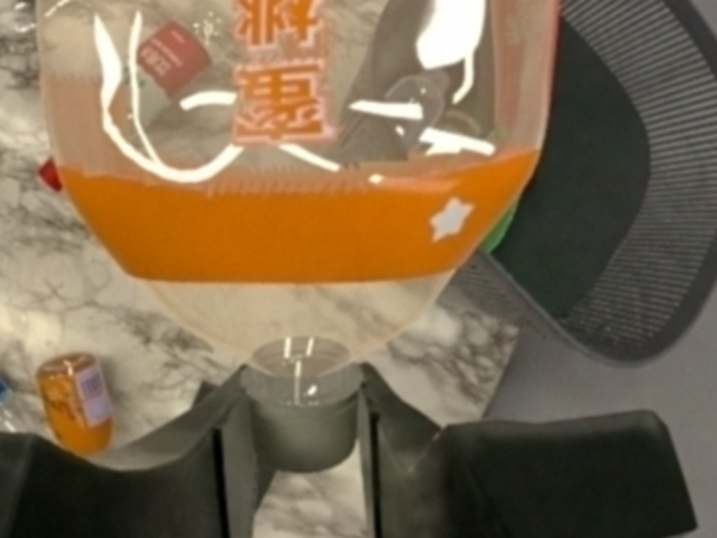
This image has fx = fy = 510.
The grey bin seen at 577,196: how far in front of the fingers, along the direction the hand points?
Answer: 27.2 centimetres
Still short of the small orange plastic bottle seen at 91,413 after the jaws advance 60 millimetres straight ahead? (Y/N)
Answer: Y
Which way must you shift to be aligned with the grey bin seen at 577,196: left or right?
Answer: right
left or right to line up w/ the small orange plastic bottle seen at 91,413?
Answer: left
